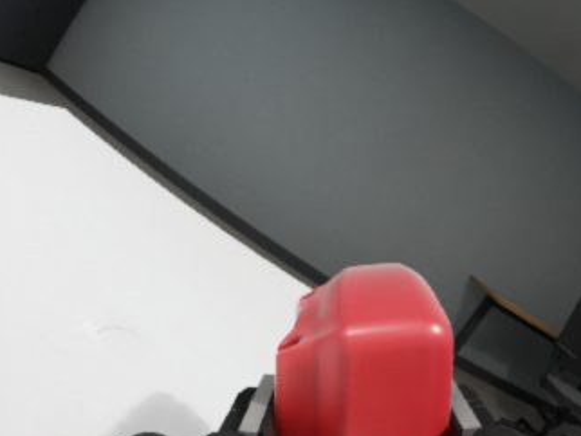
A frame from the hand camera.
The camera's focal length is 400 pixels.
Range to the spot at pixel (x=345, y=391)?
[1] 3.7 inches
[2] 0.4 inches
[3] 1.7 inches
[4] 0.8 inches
1
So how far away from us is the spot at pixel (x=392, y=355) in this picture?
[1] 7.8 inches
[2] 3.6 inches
2
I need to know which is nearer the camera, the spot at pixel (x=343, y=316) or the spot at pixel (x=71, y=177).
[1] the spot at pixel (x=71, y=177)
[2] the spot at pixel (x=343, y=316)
2
